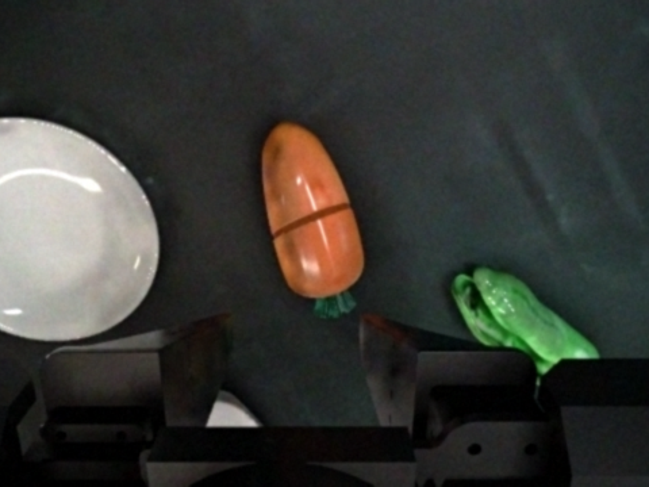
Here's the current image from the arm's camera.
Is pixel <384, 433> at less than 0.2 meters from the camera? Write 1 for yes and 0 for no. 1
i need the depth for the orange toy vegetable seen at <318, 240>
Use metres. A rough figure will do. 0.22
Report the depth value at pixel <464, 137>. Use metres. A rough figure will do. 0.25
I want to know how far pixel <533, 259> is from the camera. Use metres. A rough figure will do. 0.27
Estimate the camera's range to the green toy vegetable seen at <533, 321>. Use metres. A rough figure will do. 0.26
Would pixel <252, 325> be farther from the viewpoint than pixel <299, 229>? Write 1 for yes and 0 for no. 1
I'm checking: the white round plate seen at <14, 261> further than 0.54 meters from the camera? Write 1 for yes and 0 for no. 0
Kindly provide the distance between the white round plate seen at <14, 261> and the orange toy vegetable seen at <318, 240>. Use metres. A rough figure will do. 0.14
